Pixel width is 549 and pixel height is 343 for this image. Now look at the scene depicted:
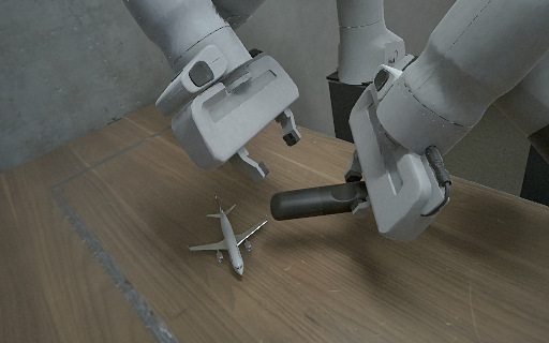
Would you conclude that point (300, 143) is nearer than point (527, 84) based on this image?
No

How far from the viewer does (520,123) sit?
1.188 ft

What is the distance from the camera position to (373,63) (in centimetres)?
91.9

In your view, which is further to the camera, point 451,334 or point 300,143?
point 300,143

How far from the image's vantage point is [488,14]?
0.29m

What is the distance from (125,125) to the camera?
1.05 metres

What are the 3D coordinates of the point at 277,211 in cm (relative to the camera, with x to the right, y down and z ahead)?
(0.3, 5.2, 47.3)

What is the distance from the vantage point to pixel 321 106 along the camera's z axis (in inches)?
64.21

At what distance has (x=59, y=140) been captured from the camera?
3.349 feet

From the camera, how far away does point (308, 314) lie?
433mm

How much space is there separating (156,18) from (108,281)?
379mm

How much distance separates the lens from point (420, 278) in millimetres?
442

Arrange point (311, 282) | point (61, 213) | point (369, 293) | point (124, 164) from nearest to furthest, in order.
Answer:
point (369, 293) < point (311, 282) < point (61, 213) < point (124, 164)

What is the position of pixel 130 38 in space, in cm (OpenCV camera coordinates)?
(-41.4, -38.3, 105.4)

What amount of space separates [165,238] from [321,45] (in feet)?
3.86

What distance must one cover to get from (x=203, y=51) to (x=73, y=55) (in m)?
0.76

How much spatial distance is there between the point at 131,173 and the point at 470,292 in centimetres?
67.8

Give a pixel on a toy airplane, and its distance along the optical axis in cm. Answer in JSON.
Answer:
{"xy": [226, 229], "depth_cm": 55.0}
